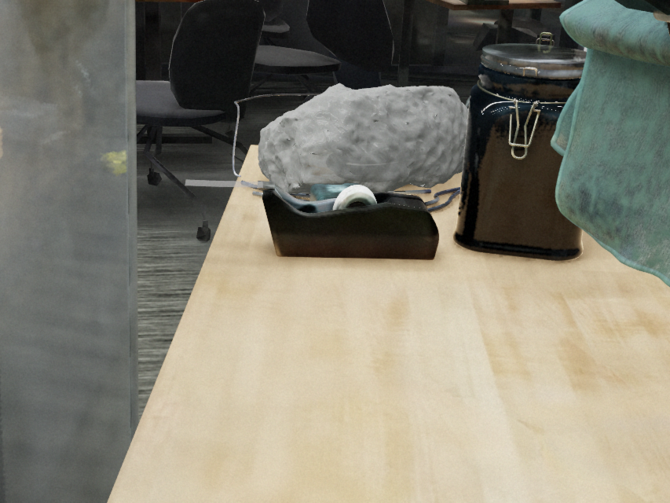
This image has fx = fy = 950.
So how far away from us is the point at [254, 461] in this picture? 550 mm
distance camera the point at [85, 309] 1036 mm
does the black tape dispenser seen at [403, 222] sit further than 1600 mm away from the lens no
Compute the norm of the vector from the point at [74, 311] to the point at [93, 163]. 164 mm
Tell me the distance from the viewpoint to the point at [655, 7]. 461 mm
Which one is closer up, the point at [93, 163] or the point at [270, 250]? the point at [270, 250]
